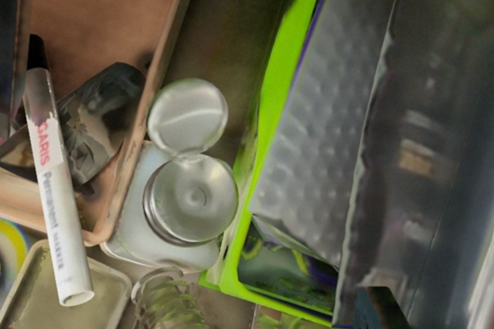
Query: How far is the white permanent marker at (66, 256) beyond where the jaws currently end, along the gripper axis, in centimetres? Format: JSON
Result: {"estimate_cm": 10.9}
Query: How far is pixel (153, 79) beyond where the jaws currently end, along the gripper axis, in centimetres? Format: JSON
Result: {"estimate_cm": 17.9}
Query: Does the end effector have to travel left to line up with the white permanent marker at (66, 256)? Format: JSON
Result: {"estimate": true}
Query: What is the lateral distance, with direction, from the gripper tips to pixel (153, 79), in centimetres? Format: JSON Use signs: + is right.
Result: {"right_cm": -1.1}
